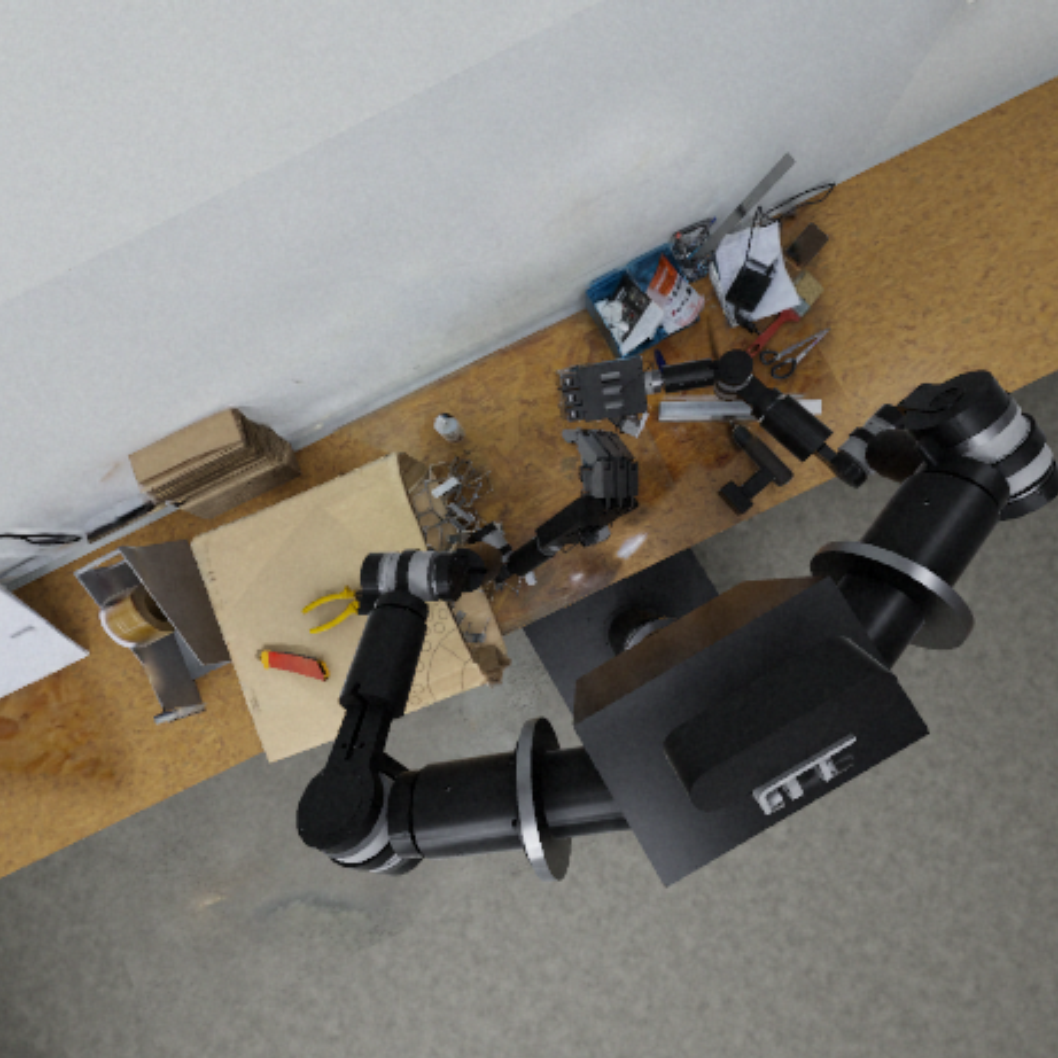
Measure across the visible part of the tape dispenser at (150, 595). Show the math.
Physical size ≈ 35.5 cm
Opposite edges: (124, 546), (196, 678)
Size in pixels = √((196 - 124)² + (678 - 546)²) = 150 px
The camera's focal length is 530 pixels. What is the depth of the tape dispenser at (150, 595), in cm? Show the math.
Distance = focal length × physical size / size in pixels = 530 × 35.5 / 150 = 125.4 cm
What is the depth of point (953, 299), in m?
1.239
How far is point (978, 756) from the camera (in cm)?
190.7
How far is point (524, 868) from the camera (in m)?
1.968
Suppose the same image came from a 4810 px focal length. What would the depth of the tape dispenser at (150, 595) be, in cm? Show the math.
Distance = focal length × physical size / size in pixels = 4810 × 35.5 / 150 = 1138.4 cm
